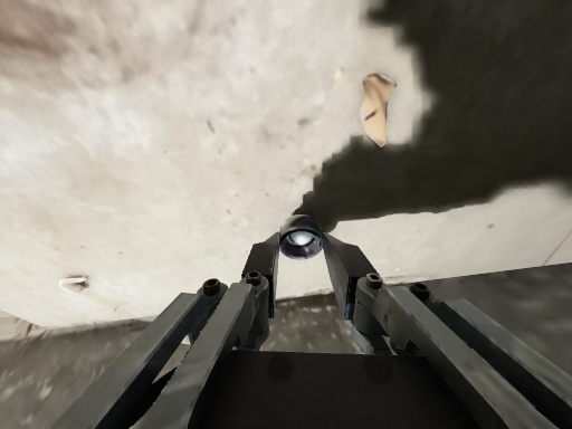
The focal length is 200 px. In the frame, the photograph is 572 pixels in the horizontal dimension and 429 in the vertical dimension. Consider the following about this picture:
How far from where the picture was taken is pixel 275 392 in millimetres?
35

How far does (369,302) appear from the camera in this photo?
62 mm

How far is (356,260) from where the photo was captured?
8.3 cm

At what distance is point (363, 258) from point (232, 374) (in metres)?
0.066

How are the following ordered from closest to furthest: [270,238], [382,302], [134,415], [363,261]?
[134,415] → [382,302] → [363,261] → [270,238]

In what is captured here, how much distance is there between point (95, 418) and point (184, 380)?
11 millimetres

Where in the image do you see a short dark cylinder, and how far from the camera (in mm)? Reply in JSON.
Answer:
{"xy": [310, 239], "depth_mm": 143}

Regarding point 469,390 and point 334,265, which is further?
point 334,265

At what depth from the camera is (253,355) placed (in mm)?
42

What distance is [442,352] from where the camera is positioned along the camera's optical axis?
0.037 metres

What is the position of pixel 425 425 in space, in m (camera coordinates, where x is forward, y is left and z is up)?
(0.032, -0.022, -0.034)

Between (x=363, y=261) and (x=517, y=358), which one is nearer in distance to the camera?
(x=517, y=358)

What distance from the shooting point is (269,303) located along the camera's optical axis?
3.03 inches

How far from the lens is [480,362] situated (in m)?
0.035

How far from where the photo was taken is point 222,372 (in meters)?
0.038

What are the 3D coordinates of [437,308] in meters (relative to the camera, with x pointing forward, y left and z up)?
(0.052, -0.040, -0.025)

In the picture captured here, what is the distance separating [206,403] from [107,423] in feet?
0.043
